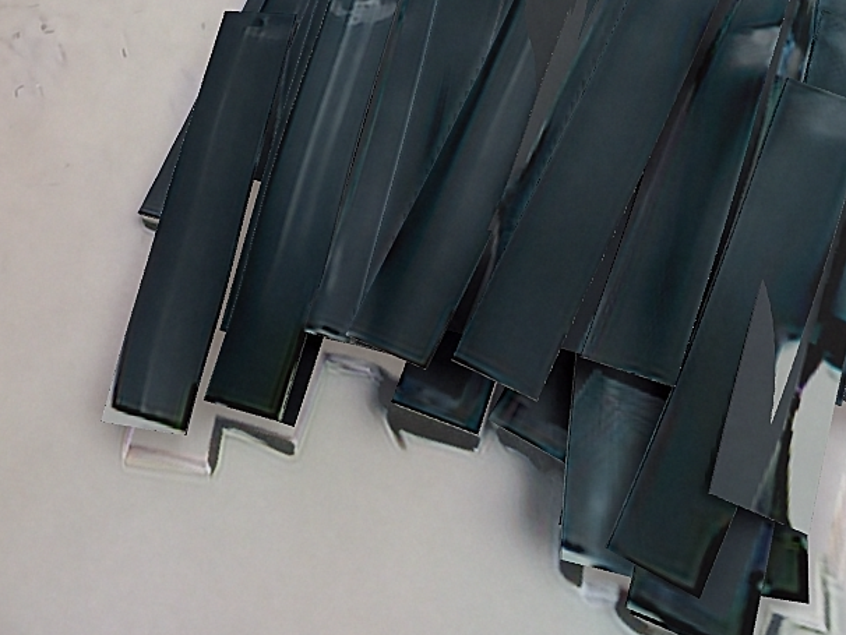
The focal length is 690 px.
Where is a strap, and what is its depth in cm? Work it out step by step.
Pixel: (775, 214)
Endpoints: (653, 574), (838, 94)
Size in pixels = sqrt((838 - 653)^2 + (574 - 94)^2) = 514 px
Physical size: about 11.1 cm
Distance = focal length * physical size / size in pixels = 690 * 11.1 / 514 = 14.9 cm
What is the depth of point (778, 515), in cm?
13.2
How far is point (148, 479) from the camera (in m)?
0.17
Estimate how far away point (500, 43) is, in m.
0.18
